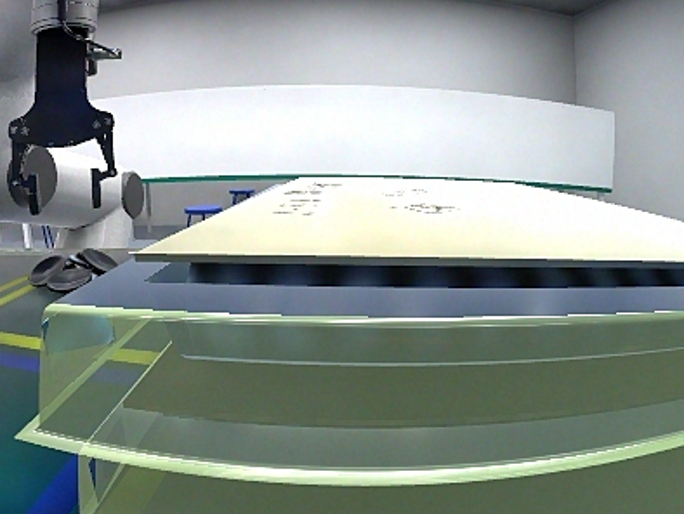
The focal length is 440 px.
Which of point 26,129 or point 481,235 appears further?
point 26,129

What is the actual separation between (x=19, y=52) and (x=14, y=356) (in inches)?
20.46

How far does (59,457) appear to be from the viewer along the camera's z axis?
12.8 centimetres

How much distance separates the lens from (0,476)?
10.9cm

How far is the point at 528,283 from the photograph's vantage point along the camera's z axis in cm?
11.6

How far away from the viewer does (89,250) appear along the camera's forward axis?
366 millimetres

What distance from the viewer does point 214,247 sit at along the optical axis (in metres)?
0.102

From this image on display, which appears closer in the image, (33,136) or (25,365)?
(25,365)

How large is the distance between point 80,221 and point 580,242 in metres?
0.851

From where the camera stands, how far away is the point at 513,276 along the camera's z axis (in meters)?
0.117

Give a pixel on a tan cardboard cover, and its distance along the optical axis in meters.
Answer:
(407, 224), 0.140 meters

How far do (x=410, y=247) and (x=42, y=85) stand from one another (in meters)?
0.323

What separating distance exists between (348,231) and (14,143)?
30.7cm

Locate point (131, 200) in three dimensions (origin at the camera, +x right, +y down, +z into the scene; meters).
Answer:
(-0.464, -0.126, 0.878)

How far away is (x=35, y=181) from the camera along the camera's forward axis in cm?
28.7

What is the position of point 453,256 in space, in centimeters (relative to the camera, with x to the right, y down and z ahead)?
(2.6, 0.0, 9.7)

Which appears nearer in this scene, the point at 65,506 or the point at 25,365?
the point at 65,506

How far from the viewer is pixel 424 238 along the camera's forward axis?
11.7cm
